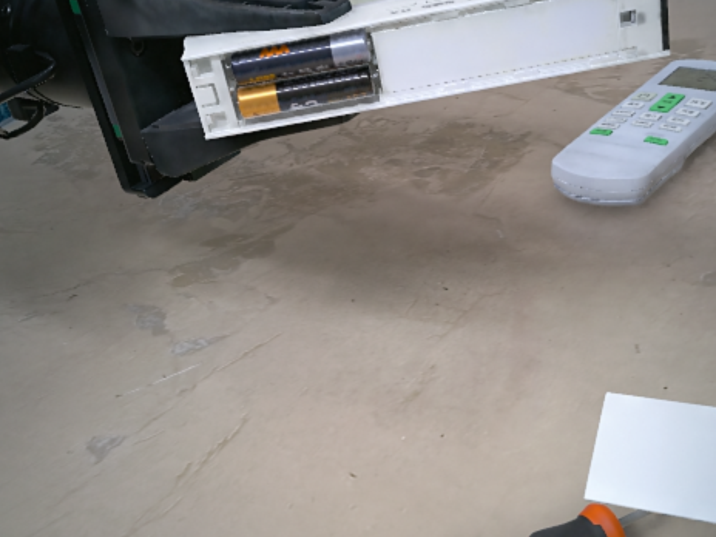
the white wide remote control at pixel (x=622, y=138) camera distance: 535 mm
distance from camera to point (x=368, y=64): 336 mm
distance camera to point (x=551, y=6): 321 mm
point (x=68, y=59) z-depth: 390 mm
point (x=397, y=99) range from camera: 336 mm
